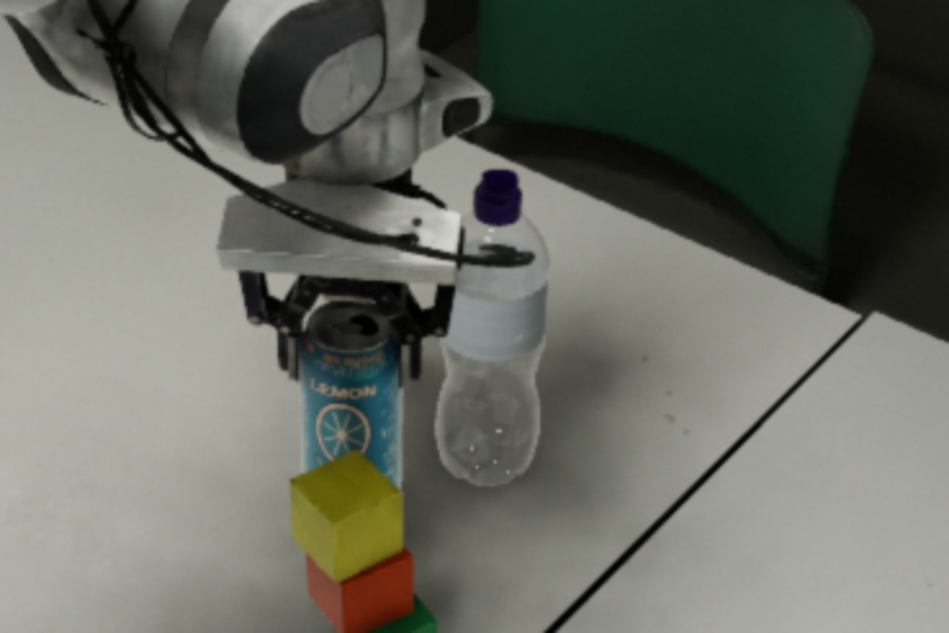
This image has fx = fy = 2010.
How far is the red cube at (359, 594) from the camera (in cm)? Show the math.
Actual span ≈ 6.6 cm
Edge pixels: (311, 598), (413, 590)
Apparent span = √((413 - 311)² + (598 - 590)²) = 102 px
Distance = focal length · actual span / apparent span = 2010 · 6.6 / 102 = 130.1 cm
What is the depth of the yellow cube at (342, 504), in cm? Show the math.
Actual span ≈ 6.9 cm
Edge pixels: (322, 463), (372, 564)
Apparent span = √((372 - 322)² + (564 - 463)²) = 113 px
Distance = focal length · actual span / apparent span = 2010 · 6.9 / 113 = 122.7 cm
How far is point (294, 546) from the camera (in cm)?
138.2
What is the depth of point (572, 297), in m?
1.627
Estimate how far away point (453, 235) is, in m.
1.115
